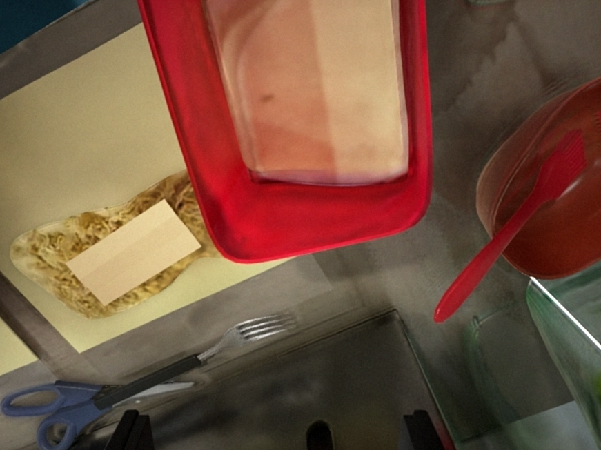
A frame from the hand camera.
Q1. By what amount is the black handled fork at (239, 338) deeper than the rectangular cheese strip at (114, 270), in centimeters? Answer in JSON.
A1. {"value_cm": 5.6}

Q2. Of the blue handled scissors at (71, 390) and the red pastry brush at (559, 160), which is a longer way from the camera? Answer in JSON.
A2. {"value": "blue handled scissors"}

Q3. Pick the nearer of the yellow filled dough sheet at (79, 114) and the spot at pixel (392, 29). Answer in JSON.
A3. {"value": "spot at pixel (392, 29)"}

